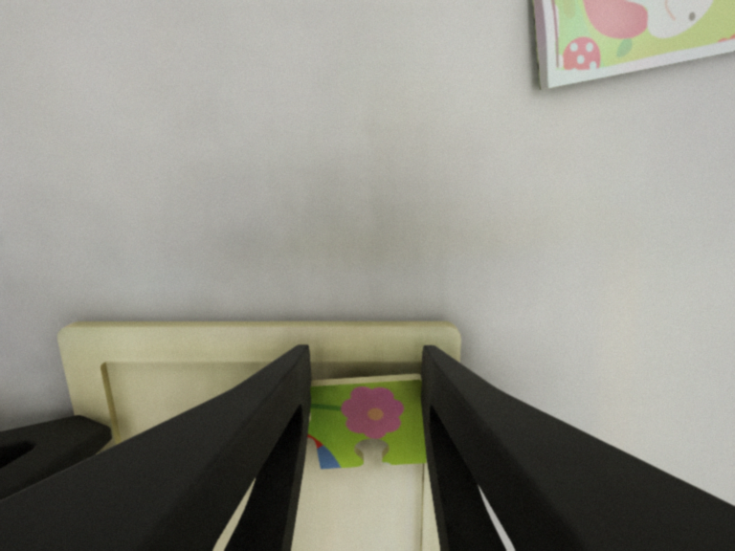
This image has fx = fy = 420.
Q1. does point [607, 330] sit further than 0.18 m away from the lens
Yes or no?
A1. No

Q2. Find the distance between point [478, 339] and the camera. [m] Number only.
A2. 0.115

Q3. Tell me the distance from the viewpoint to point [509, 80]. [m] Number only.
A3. 0.097

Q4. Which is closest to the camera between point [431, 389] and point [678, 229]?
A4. point [431, 389]

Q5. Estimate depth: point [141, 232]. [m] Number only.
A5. 0.107

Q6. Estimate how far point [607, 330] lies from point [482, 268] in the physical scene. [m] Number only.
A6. 0.040

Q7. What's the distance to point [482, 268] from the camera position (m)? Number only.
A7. 0.110

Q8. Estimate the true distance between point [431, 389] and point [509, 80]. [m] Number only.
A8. 0.073

